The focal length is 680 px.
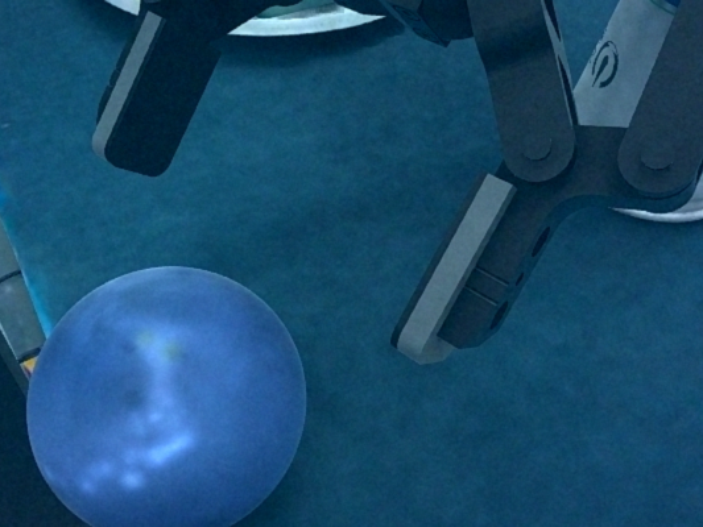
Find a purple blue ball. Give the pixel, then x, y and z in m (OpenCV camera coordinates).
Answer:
[209,443], at (-0.027, 0.035, 0.131)

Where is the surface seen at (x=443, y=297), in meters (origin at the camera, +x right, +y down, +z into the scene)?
(0.017, 0.006, 0.126)

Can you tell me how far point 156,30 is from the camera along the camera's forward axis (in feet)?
0.526

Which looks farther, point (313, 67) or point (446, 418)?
point (313, 67)

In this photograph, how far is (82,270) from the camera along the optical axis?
8.75 inches

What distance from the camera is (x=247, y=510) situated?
0.146 meters

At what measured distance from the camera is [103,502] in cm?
13.2

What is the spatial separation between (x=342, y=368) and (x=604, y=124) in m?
0.130

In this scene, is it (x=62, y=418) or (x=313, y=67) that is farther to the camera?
(x=313, y=67)

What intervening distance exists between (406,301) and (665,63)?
0.124 meters

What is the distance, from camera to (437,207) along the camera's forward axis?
253 mm

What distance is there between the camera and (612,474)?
189mm

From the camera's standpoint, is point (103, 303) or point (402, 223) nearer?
point (103, 303)

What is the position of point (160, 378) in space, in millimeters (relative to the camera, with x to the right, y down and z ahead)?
(-37, 22, 129)

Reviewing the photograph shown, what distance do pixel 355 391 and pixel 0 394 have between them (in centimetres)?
30.2

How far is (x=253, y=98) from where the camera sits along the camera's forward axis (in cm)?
29.0

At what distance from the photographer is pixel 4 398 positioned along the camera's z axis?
41.3 cm

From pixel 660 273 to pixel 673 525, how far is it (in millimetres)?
90
